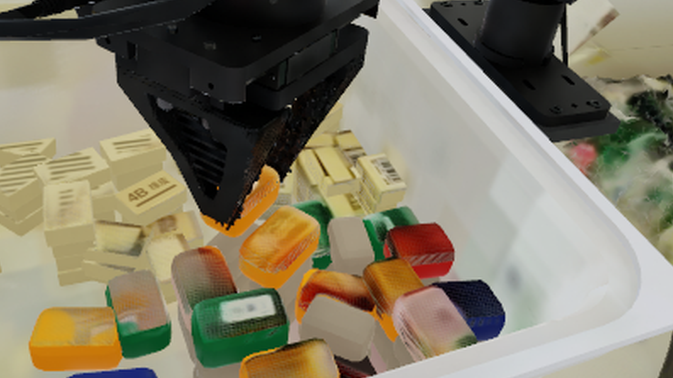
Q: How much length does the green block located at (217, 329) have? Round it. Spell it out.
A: four centimetres
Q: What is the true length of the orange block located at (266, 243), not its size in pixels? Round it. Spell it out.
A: four centimetres
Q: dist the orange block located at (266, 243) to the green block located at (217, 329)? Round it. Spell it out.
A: five centimetres
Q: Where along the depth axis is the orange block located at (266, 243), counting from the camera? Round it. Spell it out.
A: twenty-nine centimetres
